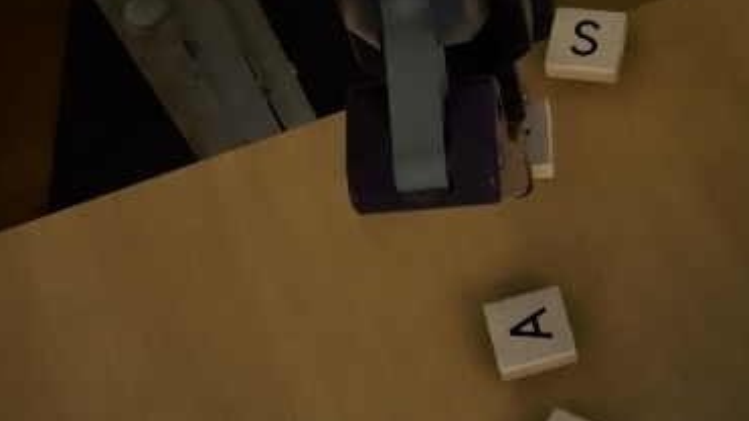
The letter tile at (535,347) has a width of 1.9cm.
